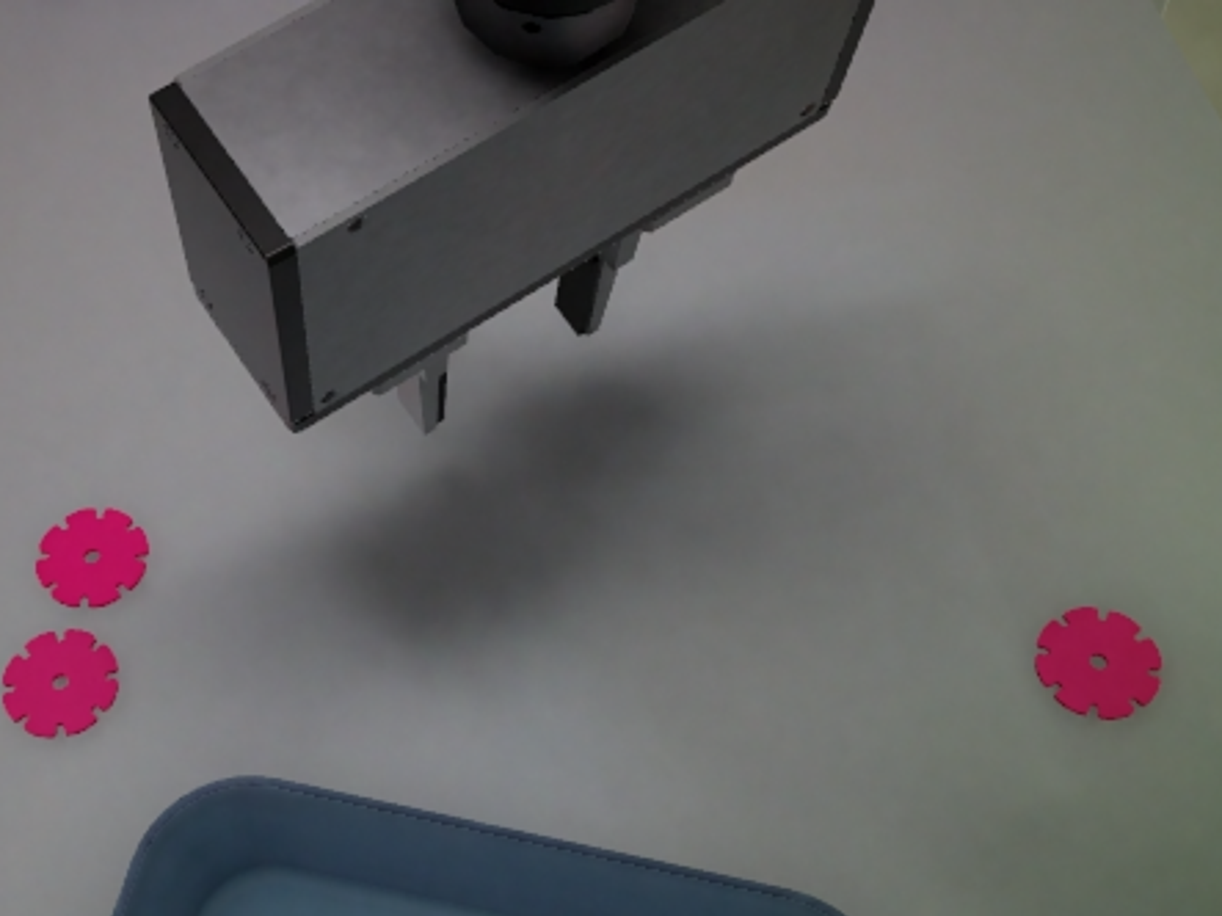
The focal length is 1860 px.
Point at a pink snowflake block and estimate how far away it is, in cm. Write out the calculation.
Location: (1113, 633)
Endpoints: (1048, 653), (1149, 673)
Size in pixels = √((1149 - 1048)² + (673 - 653)²) = 103 px
True size ≈ 2.7 cm
Depth = focal length × true size / size in pixels = 1860 × 2.7 / 103 = 48.8 cm
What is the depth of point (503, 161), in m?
0.360
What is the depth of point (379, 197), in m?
0.343
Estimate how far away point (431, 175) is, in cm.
34.7
